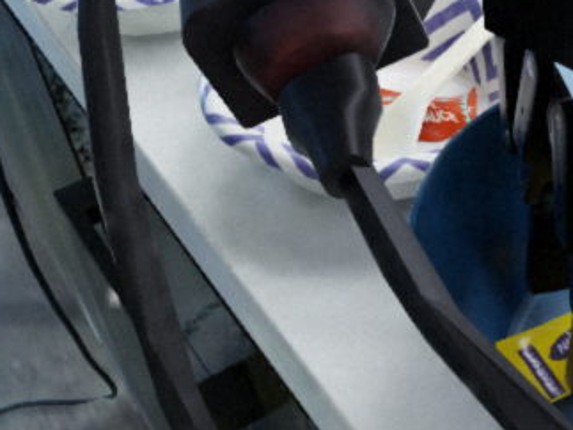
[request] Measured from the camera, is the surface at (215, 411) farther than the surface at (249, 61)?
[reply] yes
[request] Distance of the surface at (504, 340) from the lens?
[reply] 13.3 inches
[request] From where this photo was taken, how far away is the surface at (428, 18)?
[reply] 18.7 inches
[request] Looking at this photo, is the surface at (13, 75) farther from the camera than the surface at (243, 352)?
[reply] yes
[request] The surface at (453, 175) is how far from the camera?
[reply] 13.2 inches
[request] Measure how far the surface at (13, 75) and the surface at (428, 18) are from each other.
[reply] 18.3 inches
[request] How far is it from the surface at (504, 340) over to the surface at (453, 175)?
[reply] 2.3 inches
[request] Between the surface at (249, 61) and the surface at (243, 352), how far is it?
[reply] 12.9 inches
